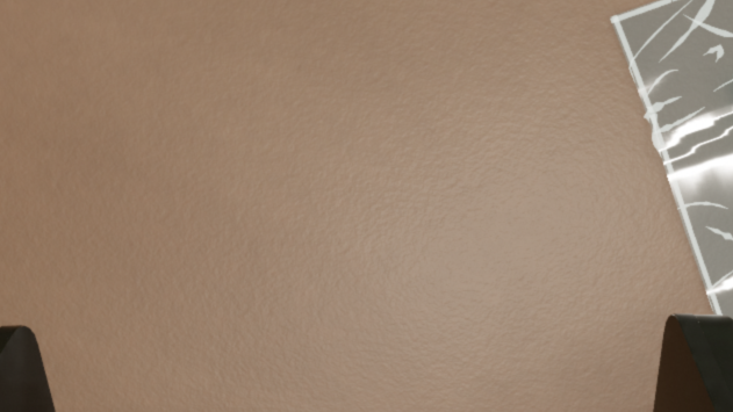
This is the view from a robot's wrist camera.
What is the distance that the fingertips are from point (80, 163) (inches)? Round it. Spell it out.
six inches
How far ahead of the fingertips is point (23, 14), measured along the gripper's pointing direction (inches)? Round it. Spell it out.
five inches
Tell me the gap between the fingertips and point (376, 367). (Unit: inches) Round it. Spell it out.
six inches
Relative to the hand, does point (23, 14) fall on the left or right?
left
